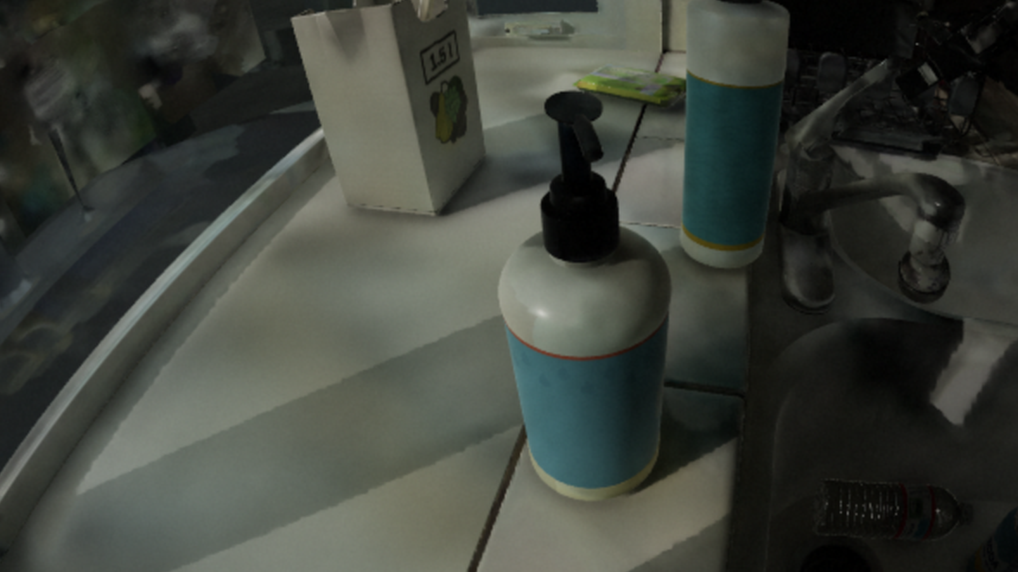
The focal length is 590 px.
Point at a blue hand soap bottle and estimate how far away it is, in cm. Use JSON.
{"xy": [600, 344], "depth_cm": 19.8}
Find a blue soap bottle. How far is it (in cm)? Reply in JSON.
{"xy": [723, 156], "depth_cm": 33.0}
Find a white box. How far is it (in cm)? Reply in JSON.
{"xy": [370, 123], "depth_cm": 41.8}
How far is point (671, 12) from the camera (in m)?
0.694
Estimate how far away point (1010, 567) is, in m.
0.426
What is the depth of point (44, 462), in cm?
29.8
